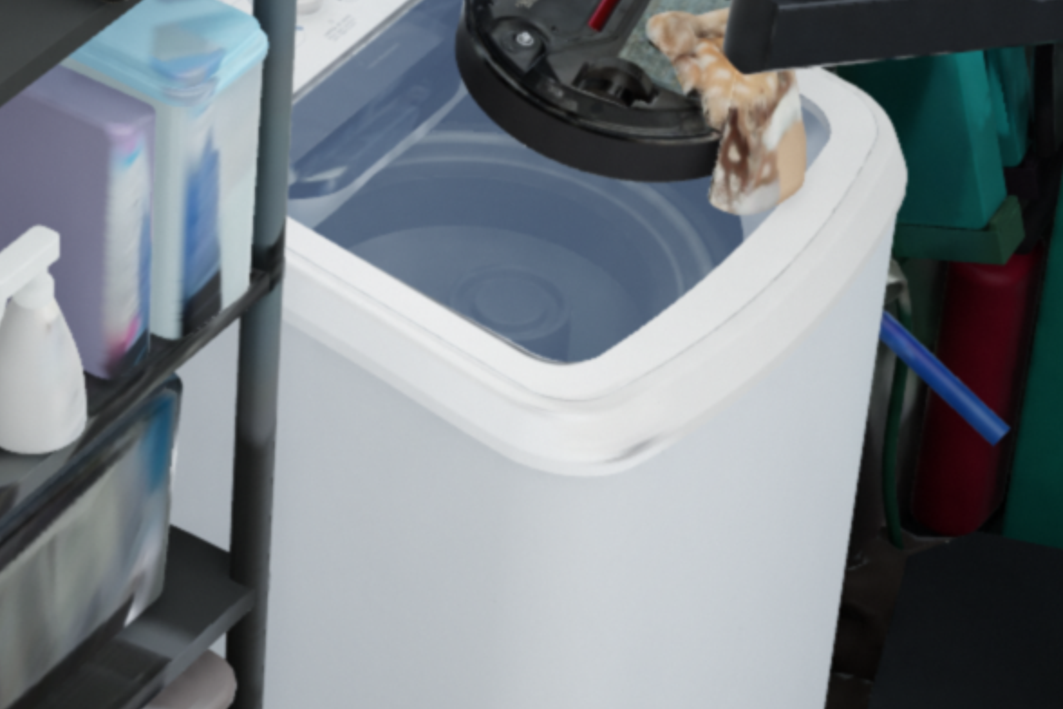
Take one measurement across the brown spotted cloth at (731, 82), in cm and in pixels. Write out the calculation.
Physical span ~ 18.4 cm
Edges: (705, 13), (777, 204)
Span in the image = sqrt((777 - 705)**2 + (204 - 13)**2) = 204 px
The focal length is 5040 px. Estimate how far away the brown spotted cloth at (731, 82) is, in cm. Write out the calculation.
Depth = focal length * physical span / span in the image = 5040 * 18.4 / 204 = 454.6 cm
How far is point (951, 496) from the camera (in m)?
5.55
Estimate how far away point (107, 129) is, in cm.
396.2
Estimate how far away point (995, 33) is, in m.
4.18
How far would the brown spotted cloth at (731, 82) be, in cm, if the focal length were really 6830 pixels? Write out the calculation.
Depth = focal length * physical span / span in the image = 6830 * 18.4 / 204 = 616.0 cm
